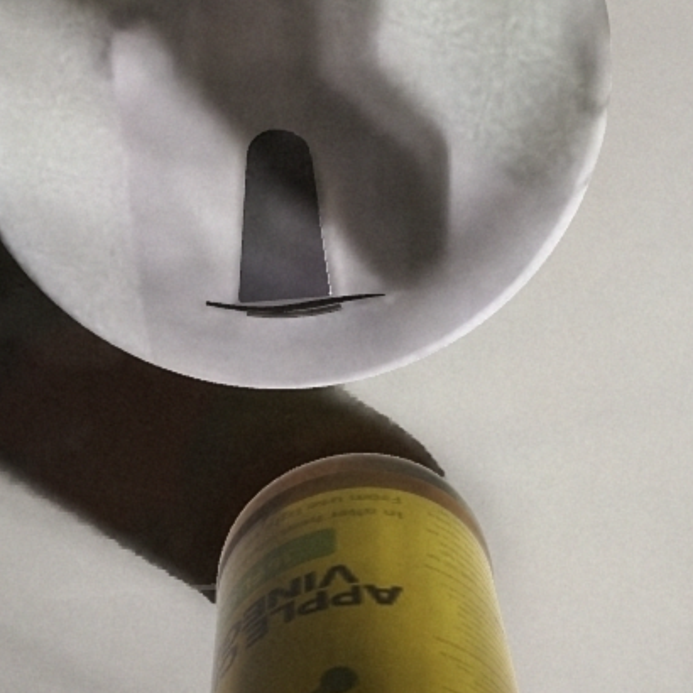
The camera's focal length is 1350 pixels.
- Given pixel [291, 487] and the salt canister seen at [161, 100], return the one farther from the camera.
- The farther one is pixel [291, 487].
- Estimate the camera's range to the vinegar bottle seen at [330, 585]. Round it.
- 29 cm from the camera.
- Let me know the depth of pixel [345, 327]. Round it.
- Its depth is about 19 cm.
